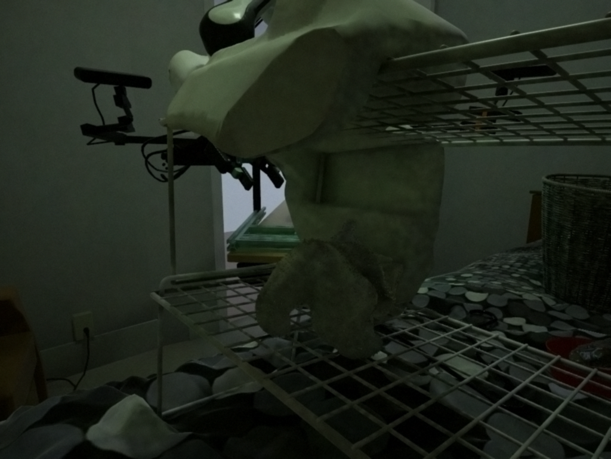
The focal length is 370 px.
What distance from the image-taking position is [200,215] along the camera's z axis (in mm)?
2132

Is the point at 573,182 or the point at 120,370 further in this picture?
the point at 120,370

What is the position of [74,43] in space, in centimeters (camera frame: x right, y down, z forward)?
(-103.5, -82.9, 165.7)

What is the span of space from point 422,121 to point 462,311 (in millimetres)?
583

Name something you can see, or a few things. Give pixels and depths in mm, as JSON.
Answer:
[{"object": "white wire rack", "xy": [299, 410], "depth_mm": 221}, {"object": "wire shelf", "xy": [536, 38], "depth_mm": 121}, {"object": "plush toy", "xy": [335, 270], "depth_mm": 305}]

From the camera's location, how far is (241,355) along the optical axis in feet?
2.040

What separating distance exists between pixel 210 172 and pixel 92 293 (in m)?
0.878

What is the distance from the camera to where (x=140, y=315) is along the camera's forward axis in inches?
80.41

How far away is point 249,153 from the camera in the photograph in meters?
0.158

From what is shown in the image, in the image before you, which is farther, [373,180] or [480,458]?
[373,180]

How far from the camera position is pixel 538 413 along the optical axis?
47.7 cm

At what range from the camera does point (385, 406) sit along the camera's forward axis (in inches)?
18.55

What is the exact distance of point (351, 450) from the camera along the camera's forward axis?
0.627ft

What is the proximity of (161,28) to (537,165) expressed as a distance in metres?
2.002

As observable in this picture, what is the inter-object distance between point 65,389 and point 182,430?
172.3cm

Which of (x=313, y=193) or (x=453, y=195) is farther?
(x=453, y=195)

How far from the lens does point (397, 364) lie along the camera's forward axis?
1.917ft

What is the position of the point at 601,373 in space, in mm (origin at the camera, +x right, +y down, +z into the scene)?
(248, 120, 310)
